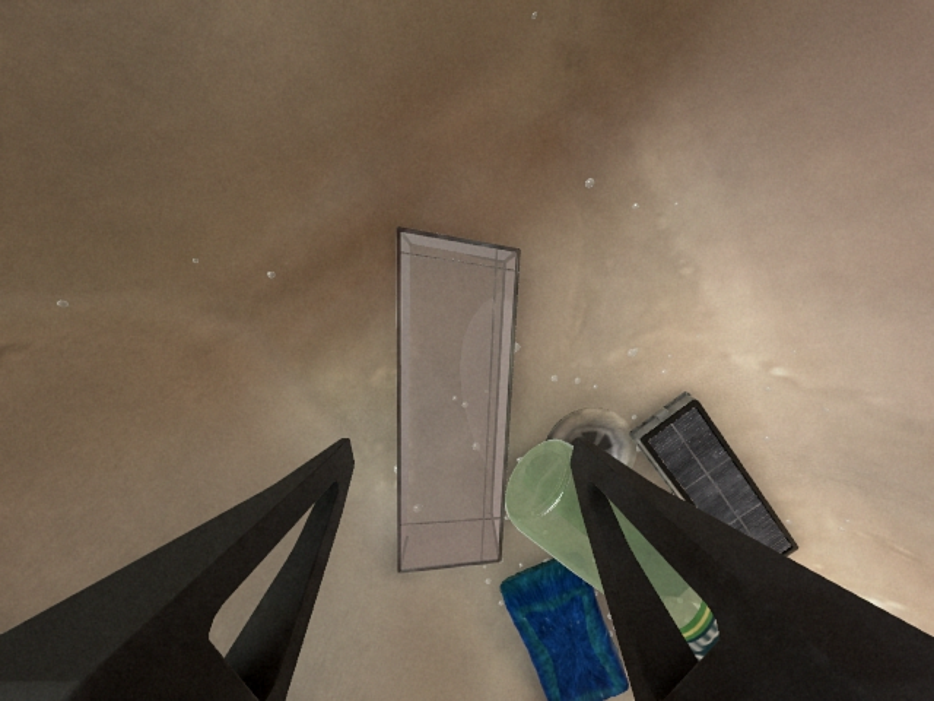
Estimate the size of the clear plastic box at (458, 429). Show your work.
True span ~ 18.8 cm
Edge pixels: (458, 236), (458, 568)
Apparent span = 568 - 236 = 332 px
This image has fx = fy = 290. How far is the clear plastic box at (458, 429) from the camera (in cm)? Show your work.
Depth = focal length * true span / apparent span = 290 * 18.8 / 332 = 16.4 cm
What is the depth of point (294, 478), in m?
0.08
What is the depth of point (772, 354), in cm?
17.3
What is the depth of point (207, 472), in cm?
13.0
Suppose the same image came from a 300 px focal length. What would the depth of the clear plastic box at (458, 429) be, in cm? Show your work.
Depth = focal length * true span / apparent span = 300 * 18.8 / 332 = 17.0 cm
